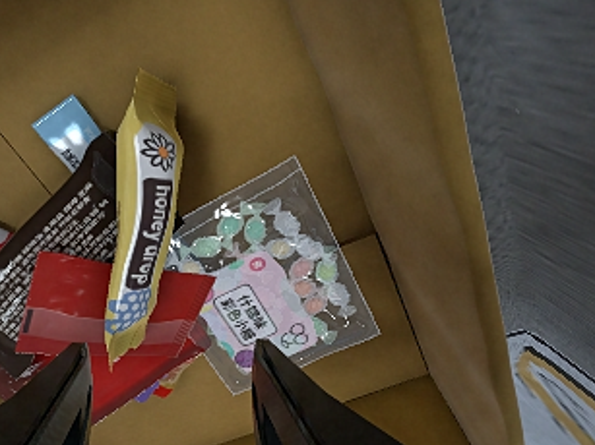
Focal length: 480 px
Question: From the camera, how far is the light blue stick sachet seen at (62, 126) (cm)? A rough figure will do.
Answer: 19 centimetres.

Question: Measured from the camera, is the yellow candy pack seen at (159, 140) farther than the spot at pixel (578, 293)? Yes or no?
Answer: No

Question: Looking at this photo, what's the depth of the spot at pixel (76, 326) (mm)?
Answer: 192 millimetres, roughly.

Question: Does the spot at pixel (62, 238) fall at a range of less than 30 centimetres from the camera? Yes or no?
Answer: Yes

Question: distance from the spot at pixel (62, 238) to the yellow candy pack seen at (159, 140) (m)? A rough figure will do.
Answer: approx 0.06 metres

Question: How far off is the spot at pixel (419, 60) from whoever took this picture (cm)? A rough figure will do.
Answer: Roughly 10 centimetres from the viewpoint.

